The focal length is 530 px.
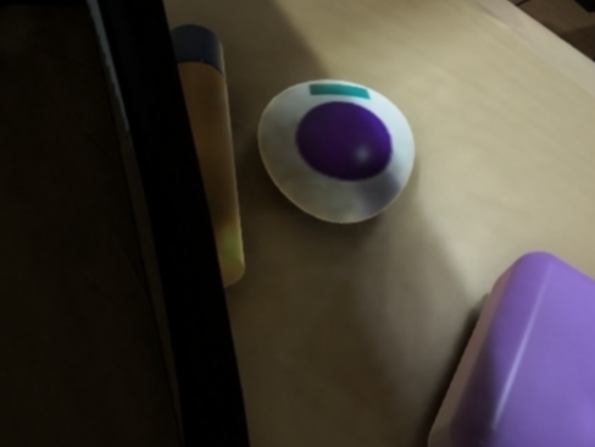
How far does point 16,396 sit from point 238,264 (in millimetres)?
44

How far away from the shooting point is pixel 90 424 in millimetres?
94

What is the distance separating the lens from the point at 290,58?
15.7 cm

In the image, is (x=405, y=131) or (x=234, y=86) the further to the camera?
(x=234, y=86)

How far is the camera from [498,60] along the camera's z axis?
0.581 ft

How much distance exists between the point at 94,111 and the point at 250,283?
0.197ft

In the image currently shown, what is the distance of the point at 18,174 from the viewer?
0.389ft

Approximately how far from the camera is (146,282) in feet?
0.360

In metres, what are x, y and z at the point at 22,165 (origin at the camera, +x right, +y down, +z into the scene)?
(-0.061, -0.013, 0.120)

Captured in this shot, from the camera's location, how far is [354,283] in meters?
0.119

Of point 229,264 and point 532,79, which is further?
point 532,79

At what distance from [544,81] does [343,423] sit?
13.6 cm

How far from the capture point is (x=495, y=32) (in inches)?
7.35

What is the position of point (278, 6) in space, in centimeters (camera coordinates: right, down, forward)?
(-0.6, -7.1, 17.0)

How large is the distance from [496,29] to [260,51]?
92 millimetres

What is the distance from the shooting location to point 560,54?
0.187 m

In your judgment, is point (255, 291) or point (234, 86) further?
point (234, 86)

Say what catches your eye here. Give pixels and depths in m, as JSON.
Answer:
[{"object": "small rounded white container", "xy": [344, 148], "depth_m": 0.113}]
